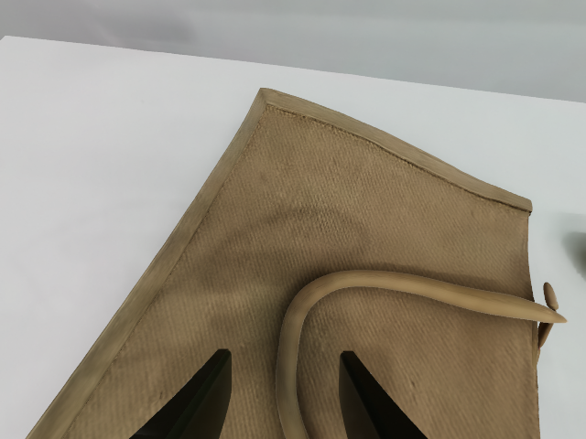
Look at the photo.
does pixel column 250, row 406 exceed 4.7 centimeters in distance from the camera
yes
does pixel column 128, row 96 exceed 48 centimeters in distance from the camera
no
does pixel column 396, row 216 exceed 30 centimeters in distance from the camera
no
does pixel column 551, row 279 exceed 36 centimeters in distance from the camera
no
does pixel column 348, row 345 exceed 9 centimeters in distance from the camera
yes
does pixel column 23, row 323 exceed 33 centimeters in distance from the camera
no
